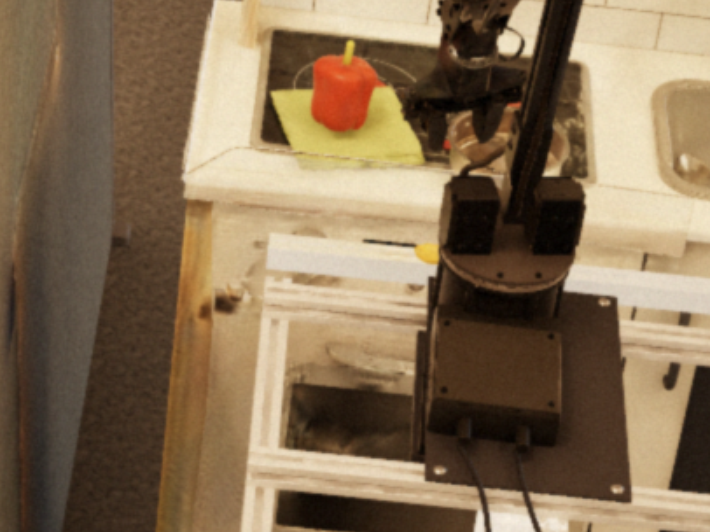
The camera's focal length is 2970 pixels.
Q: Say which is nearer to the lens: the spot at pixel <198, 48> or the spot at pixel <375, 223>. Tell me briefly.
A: That would be the spot at pixel <375, 223>.
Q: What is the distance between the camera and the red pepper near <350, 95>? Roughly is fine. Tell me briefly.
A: The camera is 2.4 m from the red pepper near <350, 95>.
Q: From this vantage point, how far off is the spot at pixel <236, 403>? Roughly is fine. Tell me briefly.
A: Roughly 2.5 m from the viewpoint.
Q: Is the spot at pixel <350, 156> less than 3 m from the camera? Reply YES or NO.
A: YES
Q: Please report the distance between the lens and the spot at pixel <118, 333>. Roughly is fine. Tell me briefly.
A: Depth: 3.3 m.
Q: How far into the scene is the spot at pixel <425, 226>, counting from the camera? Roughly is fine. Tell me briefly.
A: Approximately 2.4 m.
